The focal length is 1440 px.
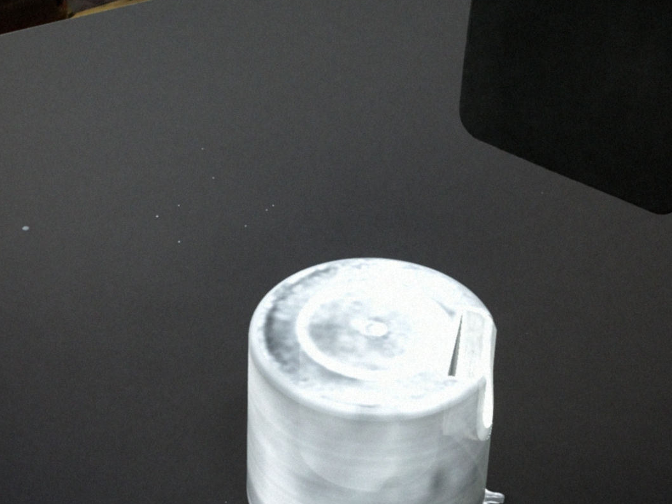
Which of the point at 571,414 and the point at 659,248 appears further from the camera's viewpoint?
the point at 659,248

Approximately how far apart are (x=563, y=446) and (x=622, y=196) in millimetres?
265

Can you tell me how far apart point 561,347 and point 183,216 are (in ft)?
0.420

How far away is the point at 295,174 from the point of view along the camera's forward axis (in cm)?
47.8

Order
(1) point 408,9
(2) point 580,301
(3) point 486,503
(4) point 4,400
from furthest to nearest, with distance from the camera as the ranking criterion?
(1) point 408,9 → (2) point 580,301 → (4) point 4,400 → (3) point 486,503

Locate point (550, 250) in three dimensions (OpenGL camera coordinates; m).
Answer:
(0.067, 0.001, -0.447)

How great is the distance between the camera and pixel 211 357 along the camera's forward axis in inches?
15.76

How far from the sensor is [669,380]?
15.66 inches

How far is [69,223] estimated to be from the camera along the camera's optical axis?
0.451m

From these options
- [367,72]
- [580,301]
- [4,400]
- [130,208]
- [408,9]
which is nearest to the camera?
[4,400]

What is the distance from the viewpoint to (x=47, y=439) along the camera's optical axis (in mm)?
372

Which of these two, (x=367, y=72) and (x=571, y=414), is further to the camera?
(x=367, y=72)

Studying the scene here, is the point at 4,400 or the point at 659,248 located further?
the point at 659,248

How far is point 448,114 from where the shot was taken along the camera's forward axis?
0.513m

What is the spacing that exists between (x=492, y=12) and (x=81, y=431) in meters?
0.276

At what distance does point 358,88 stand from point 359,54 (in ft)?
0.087

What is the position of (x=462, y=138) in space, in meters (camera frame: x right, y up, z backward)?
(0.044, 0.039, -0.499)

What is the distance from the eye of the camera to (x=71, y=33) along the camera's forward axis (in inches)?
21.81

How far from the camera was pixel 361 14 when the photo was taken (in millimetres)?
574

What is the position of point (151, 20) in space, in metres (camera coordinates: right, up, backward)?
(-0.072, 0.091, -0.565)

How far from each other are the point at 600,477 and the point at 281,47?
245mm

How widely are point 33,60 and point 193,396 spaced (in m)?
0.199

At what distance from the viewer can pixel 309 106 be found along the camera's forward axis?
51.4 cm
